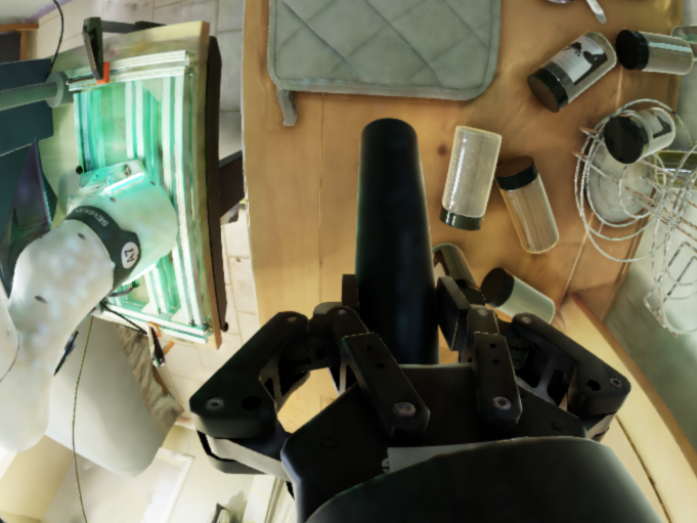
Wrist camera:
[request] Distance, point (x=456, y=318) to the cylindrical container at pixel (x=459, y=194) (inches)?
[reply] 6.9 in.
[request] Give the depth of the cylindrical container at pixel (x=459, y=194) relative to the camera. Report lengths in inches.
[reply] 11.1 in.
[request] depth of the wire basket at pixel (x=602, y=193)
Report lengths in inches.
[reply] 11.4 in.
